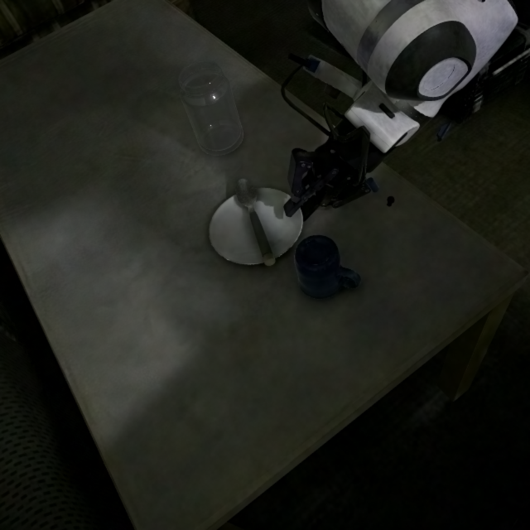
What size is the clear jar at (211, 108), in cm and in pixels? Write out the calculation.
Physical span: about 14.9 cm
Endpoints: (195, 61), (226, 153)
Span in the image = sqrt((226 - 195)^2 + (153 - 61)^2) = 97 px
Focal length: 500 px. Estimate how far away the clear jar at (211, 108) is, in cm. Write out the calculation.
Distance = focal length * physical span / span in the image = 500 * 14.9 / 97 = 76.8 cm
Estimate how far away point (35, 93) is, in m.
1.044
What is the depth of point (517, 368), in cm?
99.5
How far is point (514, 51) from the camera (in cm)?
134.1
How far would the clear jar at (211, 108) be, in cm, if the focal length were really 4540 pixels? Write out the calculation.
Distance = focal length * physical span / span in the image = 4540 * 14.9 / 97 = 697.4 cm
